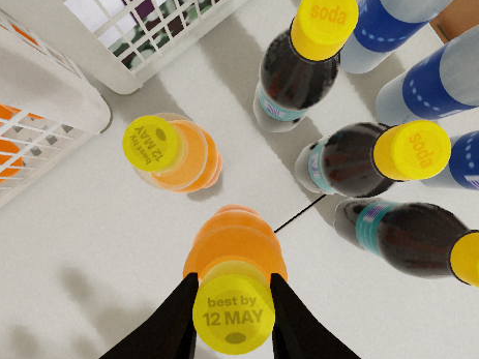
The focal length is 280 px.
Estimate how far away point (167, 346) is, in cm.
6.6
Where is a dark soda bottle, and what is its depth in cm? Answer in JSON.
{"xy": [361, 225], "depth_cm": 23.5}
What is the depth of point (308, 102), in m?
0.188
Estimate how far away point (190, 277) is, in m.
0.099
